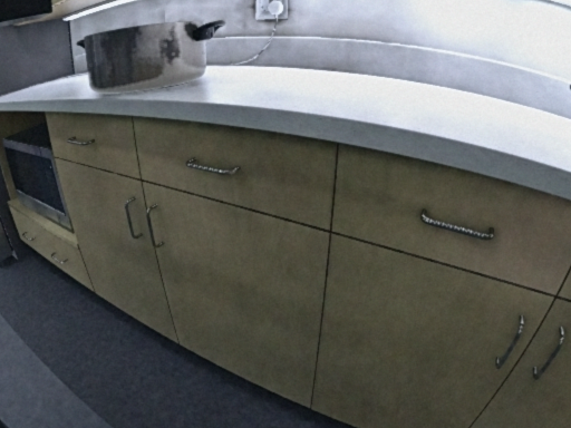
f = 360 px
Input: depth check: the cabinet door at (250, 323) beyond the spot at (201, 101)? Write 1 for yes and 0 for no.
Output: 1
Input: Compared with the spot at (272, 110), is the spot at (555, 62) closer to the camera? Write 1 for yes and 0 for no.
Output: 0
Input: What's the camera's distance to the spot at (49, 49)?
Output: Along the camera's viewing axis, the spot at (49, 49) is 142cm out.
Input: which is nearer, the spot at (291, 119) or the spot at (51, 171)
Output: Checking the spot at (291, 119) against the spot at (51, 171), the one with less depth is the spot at (291, 119).
